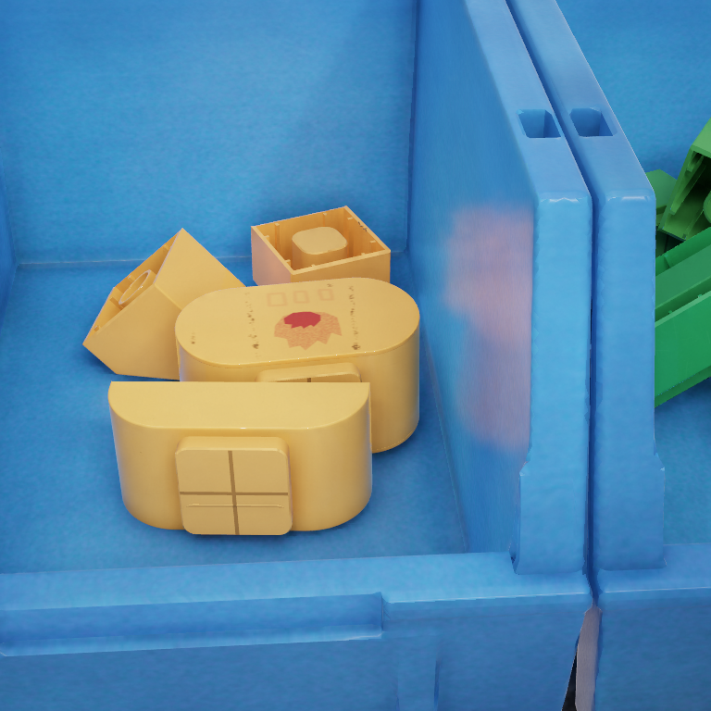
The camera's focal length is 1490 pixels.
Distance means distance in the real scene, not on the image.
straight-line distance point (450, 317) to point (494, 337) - 2.8 inches
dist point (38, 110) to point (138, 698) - 8.7 inches
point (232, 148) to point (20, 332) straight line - 3.4 inches
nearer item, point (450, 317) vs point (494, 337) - point (494, 337)
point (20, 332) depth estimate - 17.4 inches
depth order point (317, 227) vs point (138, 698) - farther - point (317, 227)
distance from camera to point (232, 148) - 18.1 inches
